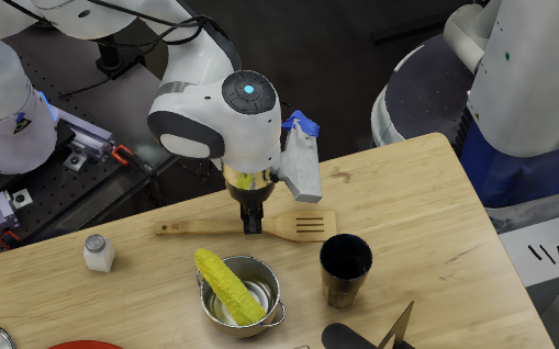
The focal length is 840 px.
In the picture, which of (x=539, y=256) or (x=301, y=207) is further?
(x=539, y=256)

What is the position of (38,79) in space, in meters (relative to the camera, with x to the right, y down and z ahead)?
(-0.473, -0.187, 1.663)

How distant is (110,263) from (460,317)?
0.56 metres

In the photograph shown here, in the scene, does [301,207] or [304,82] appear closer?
[301,207]

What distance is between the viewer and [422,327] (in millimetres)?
1304

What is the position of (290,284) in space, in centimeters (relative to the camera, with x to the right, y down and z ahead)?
(1.7, 17.6, 134.1)

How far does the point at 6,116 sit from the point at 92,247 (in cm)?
26.9

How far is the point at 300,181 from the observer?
3.970ft

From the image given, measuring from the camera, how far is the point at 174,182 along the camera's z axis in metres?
2.41

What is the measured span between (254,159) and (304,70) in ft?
5.01

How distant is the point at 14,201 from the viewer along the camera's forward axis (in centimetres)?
150.5

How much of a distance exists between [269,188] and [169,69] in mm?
230

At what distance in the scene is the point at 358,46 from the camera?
106.09 inches

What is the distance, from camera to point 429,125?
2.11m

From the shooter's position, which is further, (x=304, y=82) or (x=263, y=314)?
(x=304, y=82)

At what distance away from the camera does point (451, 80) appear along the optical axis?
2186mm

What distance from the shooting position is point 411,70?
220.0cm
